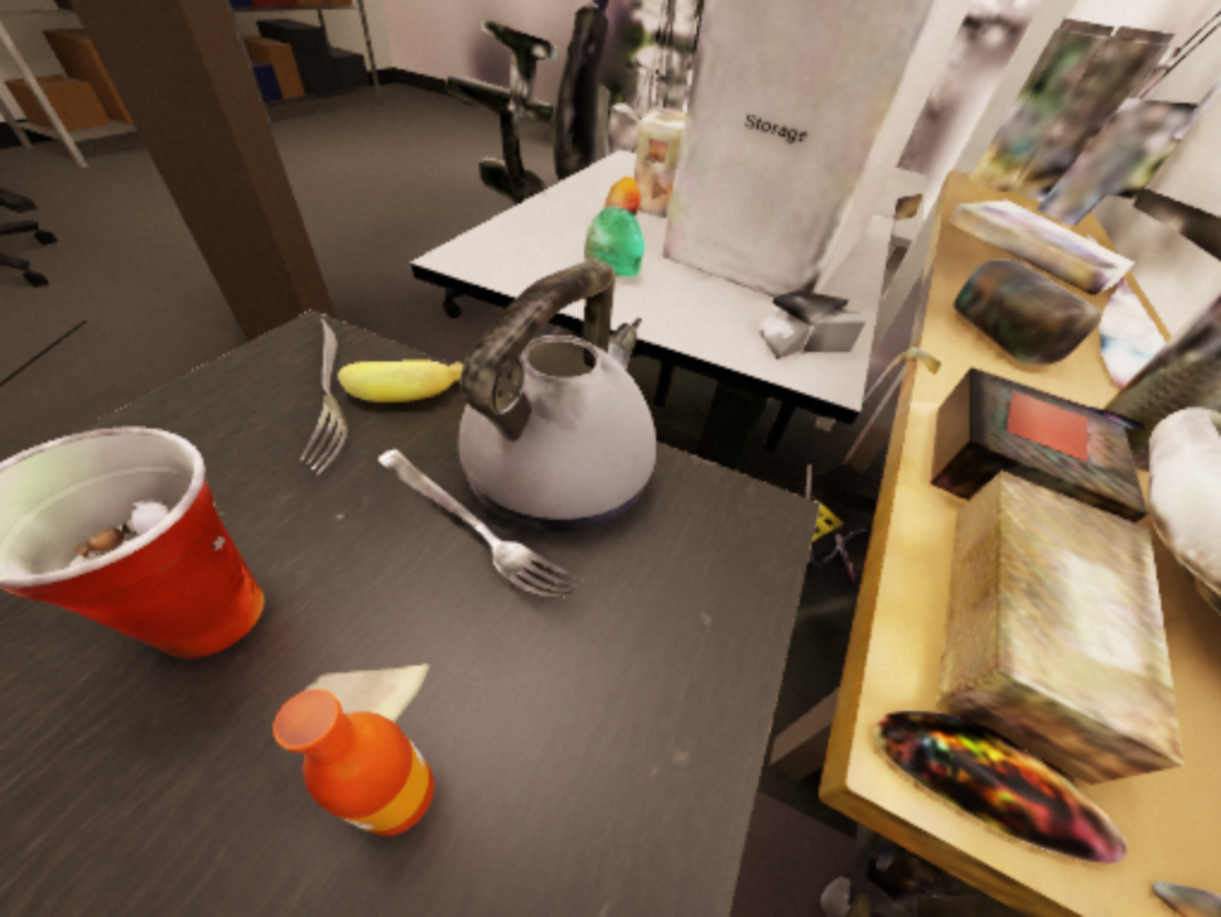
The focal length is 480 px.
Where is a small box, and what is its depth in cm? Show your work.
Pixel: (1078, 573)
Edge pixels: (1022, 479), (1067, 773)
Span in the image = sqrt((1067 - 1022)^2 + (773 - 479)^2) = 297 px
Real span: about 16.7 cm
Depth = focal length * real span / span in the image = 480 * 16.7 / 297 = 27.0 cm
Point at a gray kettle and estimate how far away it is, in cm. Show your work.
Pixel: (585, 413)
Edge pixels: (536, 280), (568, 531)
Span in the image = sqrt((568 - 536)^2 + (531 - 280)^2) = 253 px
Real span: about 14.7 cm
Depth = focal length * real span / span in the image = 480 * 14.7 / 253 = 27.9 cm
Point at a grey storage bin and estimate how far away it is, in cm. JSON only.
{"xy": [803, 180], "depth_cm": 65.4}
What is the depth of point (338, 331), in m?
0.448
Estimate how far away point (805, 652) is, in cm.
112.0
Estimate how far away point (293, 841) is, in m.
0.206
